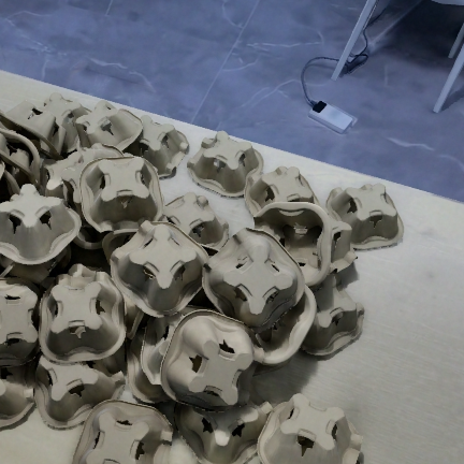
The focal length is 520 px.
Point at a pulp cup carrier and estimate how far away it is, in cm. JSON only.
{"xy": [153, 298], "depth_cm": 60.5}
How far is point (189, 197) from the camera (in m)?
0.759
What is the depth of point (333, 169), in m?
0.849
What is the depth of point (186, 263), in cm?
59.7
